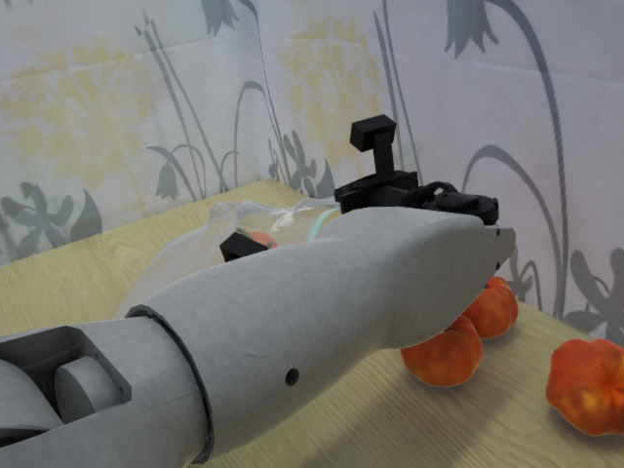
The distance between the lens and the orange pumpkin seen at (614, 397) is 47 cm.
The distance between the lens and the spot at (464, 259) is 43 cm.
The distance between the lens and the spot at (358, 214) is 45 cm.
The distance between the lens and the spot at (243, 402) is 28 cm.
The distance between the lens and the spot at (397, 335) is 39 cm.
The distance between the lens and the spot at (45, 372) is 29 cm.
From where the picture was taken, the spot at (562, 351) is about 50 cm away.
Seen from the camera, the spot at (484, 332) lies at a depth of 61 cm.
